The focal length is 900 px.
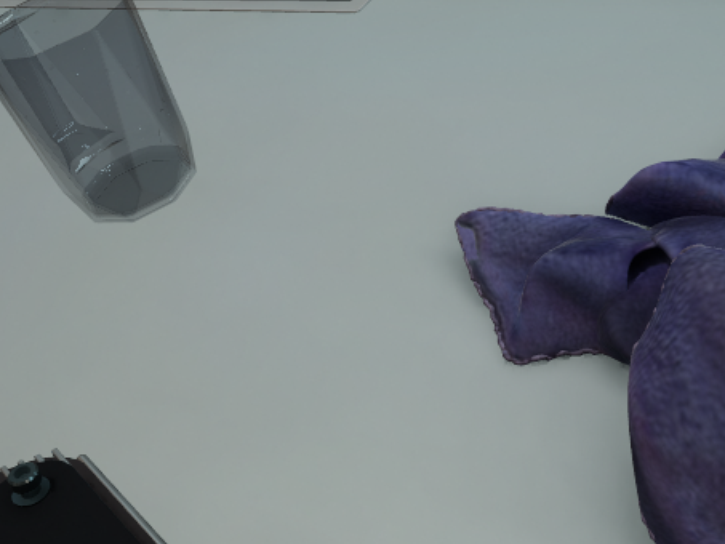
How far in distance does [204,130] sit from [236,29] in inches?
5.00

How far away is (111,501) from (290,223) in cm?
26.7

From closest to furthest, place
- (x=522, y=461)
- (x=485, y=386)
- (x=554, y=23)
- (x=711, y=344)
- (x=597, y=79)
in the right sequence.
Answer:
(x=711, y=344) → (x=522, y=461) → (x=485, y=386) → (x=597, y=79) → (x=554, y=23)

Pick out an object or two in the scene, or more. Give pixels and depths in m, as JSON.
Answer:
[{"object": "clear grey mug", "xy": [136, 156], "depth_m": 0.442}, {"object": "purple cloth", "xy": [716, 333], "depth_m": 0.241}]

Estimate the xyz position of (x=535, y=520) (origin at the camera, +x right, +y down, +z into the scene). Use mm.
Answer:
(53, 77, 279)

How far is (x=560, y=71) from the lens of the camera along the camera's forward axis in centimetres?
46.4

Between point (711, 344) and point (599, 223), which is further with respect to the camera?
point (599, 223)

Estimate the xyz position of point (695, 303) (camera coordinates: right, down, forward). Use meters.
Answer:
(0.094, 0.009, 0.252)

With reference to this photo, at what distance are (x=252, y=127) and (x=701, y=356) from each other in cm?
32.8

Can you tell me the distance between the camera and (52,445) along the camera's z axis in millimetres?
365

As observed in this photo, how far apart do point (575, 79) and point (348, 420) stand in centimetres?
22.8

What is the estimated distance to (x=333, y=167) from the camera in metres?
0.46

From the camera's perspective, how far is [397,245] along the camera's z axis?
396 millimetres

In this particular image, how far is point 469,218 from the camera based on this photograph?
367mm

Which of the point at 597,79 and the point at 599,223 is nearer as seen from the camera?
the point at 599,223

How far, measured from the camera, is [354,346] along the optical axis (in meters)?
0.36

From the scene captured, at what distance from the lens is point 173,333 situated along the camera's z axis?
39.5cm

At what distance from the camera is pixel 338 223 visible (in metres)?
0.42
